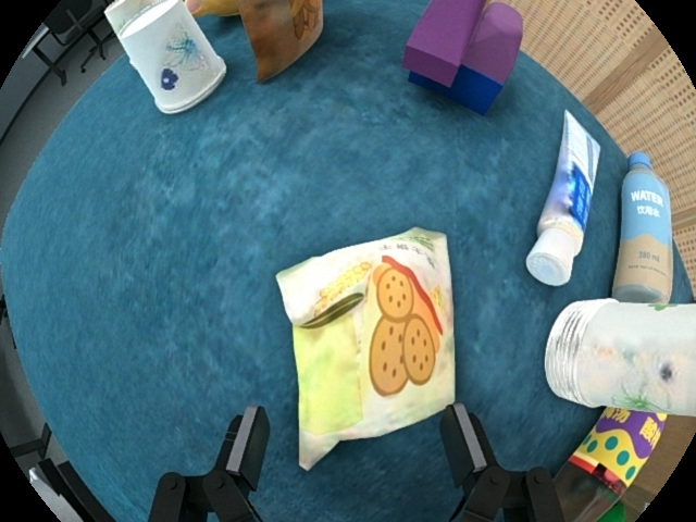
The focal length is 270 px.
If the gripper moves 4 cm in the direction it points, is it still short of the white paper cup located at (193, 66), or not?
yes
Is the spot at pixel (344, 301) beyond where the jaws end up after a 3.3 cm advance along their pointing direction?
no
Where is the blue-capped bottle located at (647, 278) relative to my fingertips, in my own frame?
right 21.7 cm, up 5.9 cm, forward 1.3 cm
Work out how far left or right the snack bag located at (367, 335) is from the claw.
right 0.4 cm
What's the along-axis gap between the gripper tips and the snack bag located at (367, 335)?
around 1.1 cm
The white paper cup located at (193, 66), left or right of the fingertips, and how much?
left 12.5 cm
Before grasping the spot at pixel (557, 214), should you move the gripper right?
yes
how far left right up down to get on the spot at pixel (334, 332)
left 1.0 cm, up 3.9 cm
